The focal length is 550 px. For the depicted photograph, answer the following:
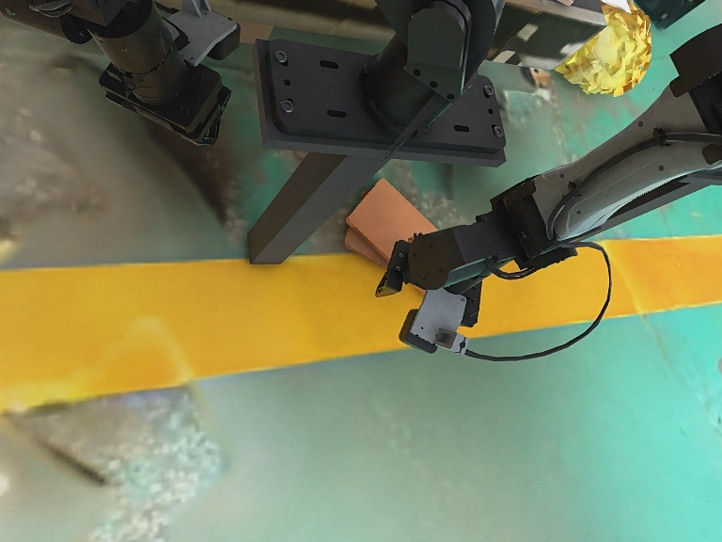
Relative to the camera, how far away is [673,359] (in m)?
1.039

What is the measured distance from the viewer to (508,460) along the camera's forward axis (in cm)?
81.2

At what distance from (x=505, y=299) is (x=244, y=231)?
0.434m

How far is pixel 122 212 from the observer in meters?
0.671

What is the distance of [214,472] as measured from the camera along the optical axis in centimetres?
63.2

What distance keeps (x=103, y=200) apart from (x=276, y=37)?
37.7 centimetres

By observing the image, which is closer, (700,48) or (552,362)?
(700,48)

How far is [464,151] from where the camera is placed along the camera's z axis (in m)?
0.451

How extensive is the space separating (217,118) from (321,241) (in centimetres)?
24.3

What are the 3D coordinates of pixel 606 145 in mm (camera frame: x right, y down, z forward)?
(185, -95, 416)

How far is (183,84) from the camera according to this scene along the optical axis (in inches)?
20.66

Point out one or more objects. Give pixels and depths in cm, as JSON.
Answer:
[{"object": "panel", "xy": [351, 244], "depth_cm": 78.9}]

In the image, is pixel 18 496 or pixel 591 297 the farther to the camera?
pixel 591 297

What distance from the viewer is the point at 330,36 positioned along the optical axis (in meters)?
0.897

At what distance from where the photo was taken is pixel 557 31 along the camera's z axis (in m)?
0.791

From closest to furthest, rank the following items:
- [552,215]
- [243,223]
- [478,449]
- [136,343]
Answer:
[552,215] < [136,343] < [243,223] < [478,449]

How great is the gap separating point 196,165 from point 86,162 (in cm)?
13.1

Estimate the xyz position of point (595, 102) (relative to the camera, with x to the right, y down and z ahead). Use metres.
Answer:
(0.496, -0.357, 1.168)
